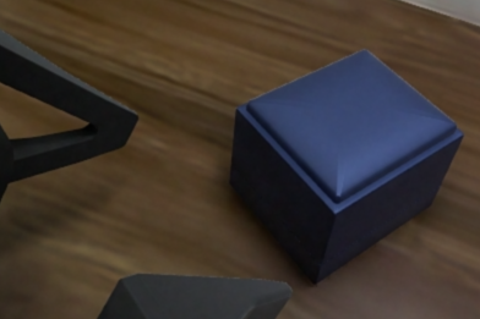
### I'm curious how wide the dark blue ring box is. In meters, please. Round it. Answer in JSON.
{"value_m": 0.08}

